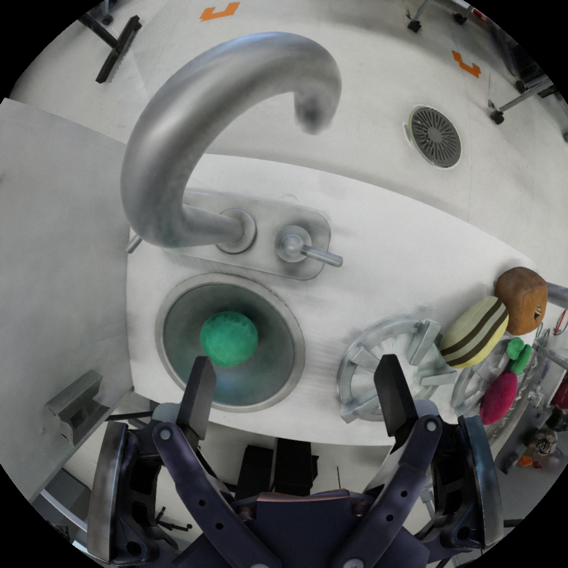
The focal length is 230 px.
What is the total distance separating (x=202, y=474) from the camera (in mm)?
52

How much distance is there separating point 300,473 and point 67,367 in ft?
1.493

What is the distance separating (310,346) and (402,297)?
10.3 cm

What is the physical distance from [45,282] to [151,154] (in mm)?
165

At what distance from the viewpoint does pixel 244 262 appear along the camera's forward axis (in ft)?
0.621

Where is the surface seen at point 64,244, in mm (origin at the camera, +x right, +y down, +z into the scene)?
(-170, -30, 120)

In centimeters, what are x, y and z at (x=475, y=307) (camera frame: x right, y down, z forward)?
(19.1, 2.3, 17.4)

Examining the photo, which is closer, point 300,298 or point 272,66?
point 272,66

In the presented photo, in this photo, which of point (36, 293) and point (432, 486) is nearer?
point (36, 293)

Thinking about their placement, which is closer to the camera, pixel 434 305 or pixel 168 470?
pixel 168 470

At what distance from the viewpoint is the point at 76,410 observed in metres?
0.121

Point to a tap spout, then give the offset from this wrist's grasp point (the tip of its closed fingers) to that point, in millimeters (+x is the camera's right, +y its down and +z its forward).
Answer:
(259, 74), offset (-13, -79, -85)

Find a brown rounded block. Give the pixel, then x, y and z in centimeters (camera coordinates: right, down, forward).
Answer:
(518,289), at (24.4, 0.5, 15.3)

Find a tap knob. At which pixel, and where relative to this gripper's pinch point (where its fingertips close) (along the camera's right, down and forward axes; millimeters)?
(291, 246), offset (-3, -57, 14)

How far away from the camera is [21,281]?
0.270 feet

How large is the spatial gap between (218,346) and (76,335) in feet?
0.464

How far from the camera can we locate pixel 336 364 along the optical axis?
22.2 centimetres

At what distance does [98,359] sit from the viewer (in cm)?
17.7

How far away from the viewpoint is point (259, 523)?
0.142ft

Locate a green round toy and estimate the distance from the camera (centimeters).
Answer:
(232,328), 22.7 centimeters

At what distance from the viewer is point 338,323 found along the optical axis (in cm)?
21.2

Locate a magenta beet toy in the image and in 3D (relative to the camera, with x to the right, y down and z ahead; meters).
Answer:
(491, 405), at (0.252, 0.147, 0.171)
